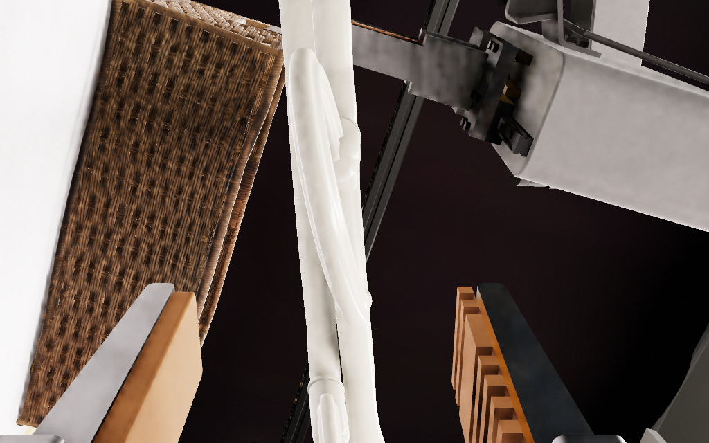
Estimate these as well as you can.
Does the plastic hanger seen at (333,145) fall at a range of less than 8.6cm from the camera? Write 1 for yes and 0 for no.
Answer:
0
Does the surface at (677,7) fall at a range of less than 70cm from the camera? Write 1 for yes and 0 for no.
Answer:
0
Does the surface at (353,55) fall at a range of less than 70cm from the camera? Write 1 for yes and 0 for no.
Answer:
1
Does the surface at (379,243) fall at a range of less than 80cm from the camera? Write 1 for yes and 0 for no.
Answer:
0
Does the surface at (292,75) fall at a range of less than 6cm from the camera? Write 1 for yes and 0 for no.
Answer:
0
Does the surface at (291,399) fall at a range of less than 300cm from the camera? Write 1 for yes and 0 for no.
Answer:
1
